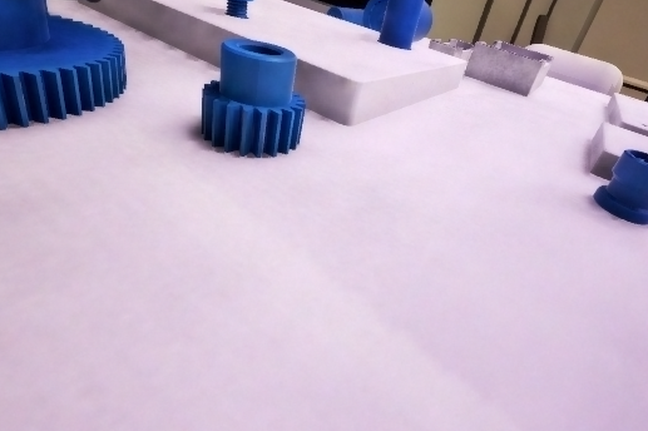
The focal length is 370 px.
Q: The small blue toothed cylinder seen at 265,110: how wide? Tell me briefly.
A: 22 millimetres, roughly.
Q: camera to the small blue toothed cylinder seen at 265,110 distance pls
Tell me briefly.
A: It's about 75 millimetres away.
